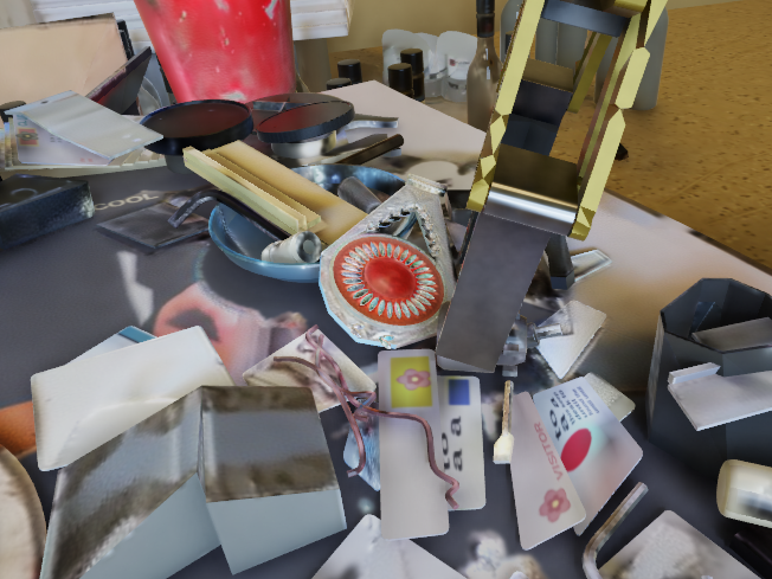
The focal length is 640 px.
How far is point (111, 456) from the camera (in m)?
0.210
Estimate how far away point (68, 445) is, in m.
0.240
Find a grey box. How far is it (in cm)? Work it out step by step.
Pixel: (270, 489)
Edges: (48, 528), (327, 448)
Apparent size = sqrt((327 - 48)^2 + (528 - 448)^2) = 290 px
Real size ≈ 8.7 cm
Distance from the camera = focal length * real size / apparent size = 640 * 8.7 / 290 = 19.2 cm
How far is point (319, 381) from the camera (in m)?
0.268
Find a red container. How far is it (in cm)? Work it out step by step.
Pixel: (205, 5)
Edges: (144, 26), (291, 12)
Apparent size = sqrt((291 - 144)^2 + (26 - 12)^2) = 148 px
Real size ≈ 14.8 cm
Distance from the camera = focal length * real size / apparent size = 640 * 14.8 / 148 = 64.0 cm
